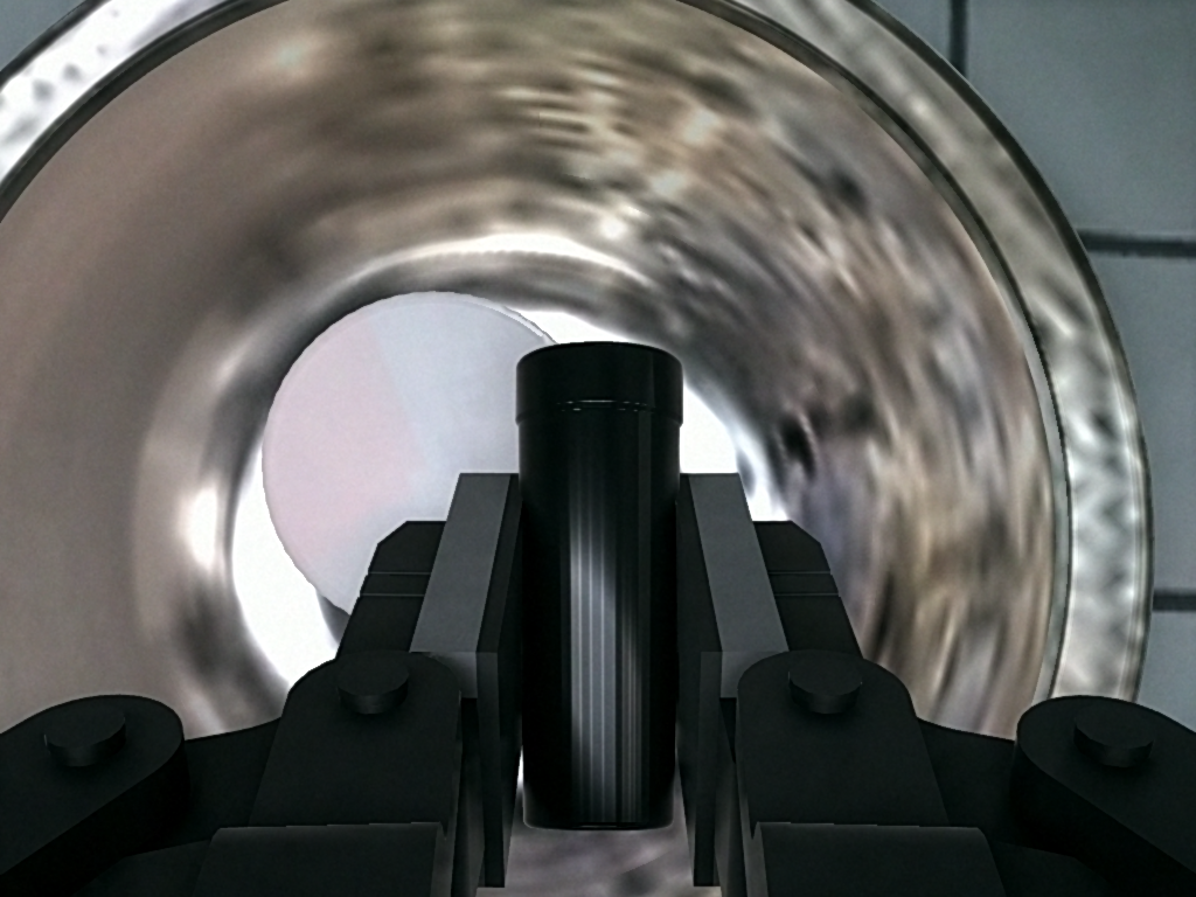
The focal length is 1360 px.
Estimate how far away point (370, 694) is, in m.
0.092
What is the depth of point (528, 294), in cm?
18.1
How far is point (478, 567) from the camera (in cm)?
11.5
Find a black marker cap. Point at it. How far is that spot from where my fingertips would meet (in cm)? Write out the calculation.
Where the fingertips would meet: at (598, 591), depth ≈ 13.4 cm
Black marker cap: at (583, 752), depth ≈ 11.9 cm
Forward = object depth - fingertip depth = 11.9 - 13.4 = -1.5 cm
Right of the fingertips ≈ -0.1 cm
Down from the fingertips ≈ 1.2 cm
Straight-line distance = √(forward² + right² + down²) = √((-1.5)² + (-0.1)² + 1.2²) = 1.9 cm
